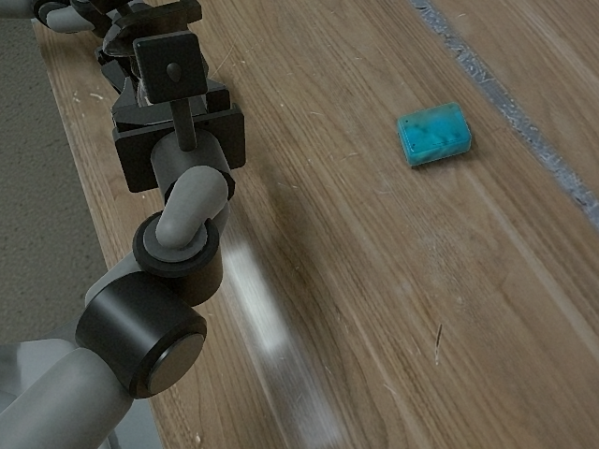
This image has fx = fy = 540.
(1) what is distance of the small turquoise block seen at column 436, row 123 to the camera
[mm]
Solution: 553 mm
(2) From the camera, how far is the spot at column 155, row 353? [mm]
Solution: 316 mm
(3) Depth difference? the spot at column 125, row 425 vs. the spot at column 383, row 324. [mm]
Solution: 323 mm
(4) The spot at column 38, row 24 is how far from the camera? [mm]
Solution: 783 mm
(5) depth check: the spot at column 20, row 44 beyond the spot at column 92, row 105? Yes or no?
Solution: Yes
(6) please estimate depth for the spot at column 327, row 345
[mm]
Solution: 519 mm
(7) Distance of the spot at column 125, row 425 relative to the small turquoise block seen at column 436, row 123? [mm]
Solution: 649 mm
